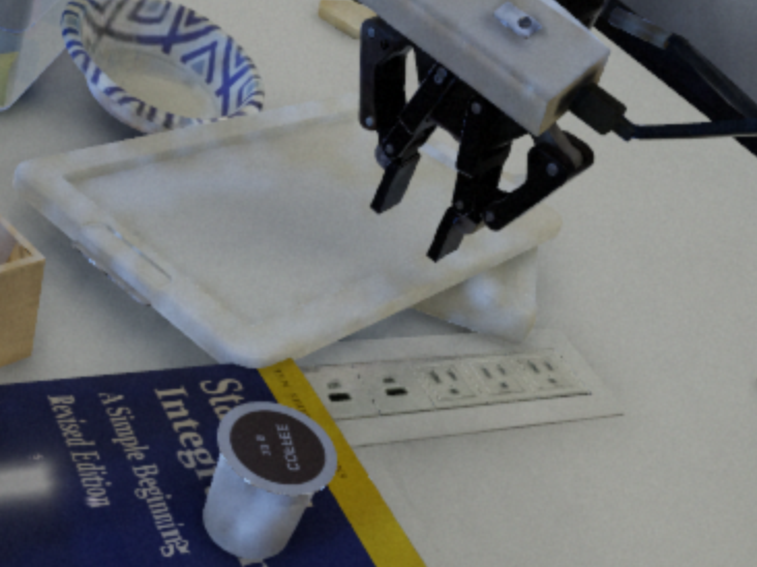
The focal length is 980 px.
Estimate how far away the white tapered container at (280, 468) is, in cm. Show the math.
Real span ~ 6.1 cm
Opposite edges: (257, 558), (284, 405)
Span in the image = sqrt((284 - 257)**2 + (558 - 405)**2) = 155 px
Distance from the camera = focal length * real span / span in the image = 980 * 6.1 / 155 = 38.6 cm
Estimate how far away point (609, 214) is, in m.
0.82
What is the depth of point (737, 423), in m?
0.65
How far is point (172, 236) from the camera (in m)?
0.56
